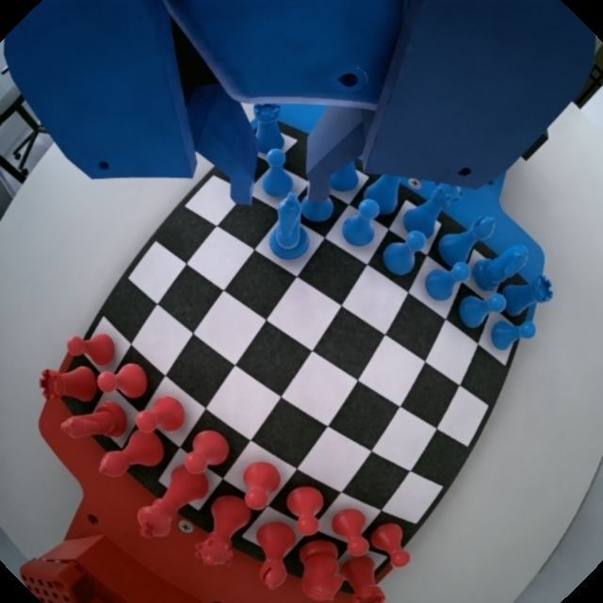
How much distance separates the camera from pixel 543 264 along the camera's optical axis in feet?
0.414

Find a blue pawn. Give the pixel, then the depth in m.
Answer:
(503, 329), 0.102 m

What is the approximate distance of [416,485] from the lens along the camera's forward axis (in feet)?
0.304

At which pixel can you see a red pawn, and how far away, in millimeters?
(127,380), 89 millimeters

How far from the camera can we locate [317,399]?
10.1 centimetres

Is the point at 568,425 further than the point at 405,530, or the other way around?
the point at 568,425

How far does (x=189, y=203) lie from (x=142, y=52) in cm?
11.3

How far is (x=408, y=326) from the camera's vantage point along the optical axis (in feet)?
0.356

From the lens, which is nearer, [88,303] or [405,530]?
[405,530]

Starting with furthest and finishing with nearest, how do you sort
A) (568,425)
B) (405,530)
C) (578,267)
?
1. (578,267)
2. (568,425)
3. (405,530)

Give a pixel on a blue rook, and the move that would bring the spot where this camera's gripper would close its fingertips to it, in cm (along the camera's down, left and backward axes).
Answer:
(515,303), offset (3.4, -11.7, -3.0)

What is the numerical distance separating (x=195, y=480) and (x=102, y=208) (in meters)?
0.164

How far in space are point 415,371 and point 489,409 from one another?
0.047 metres

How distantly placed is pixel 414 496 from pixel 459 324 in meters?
0.080

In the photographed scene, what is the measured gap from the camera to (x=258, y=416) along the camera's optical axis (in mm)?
98

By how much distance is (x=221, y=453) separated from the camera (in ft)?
0.293

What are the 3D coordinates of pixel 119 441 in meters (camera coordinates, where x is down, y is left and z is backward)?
(0.062, 0.081, -0.091)

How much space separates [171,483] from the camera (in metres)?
0.078

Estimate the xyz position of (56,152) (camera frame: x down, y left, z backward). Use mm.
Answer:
(-136, 223, -150)

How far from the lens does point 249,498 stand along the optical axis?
70 mm

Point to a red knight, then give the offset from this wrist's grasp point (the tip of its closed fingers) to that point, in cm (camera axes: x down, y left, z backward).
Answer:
[317,578], offset (13.4, -1.8, 1.2)
